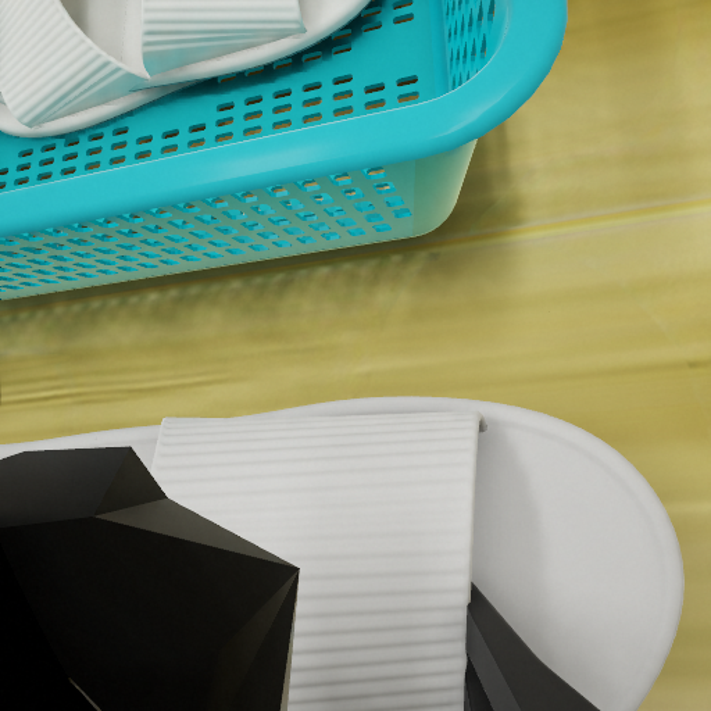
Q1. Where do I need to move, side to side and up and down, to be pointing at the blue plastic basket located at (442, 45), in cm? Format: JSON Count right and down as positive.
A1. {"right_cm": 4.9, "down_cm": -12.5}

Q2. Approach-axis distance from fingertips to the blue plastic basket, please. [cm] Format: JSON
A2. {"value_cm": 19.1}

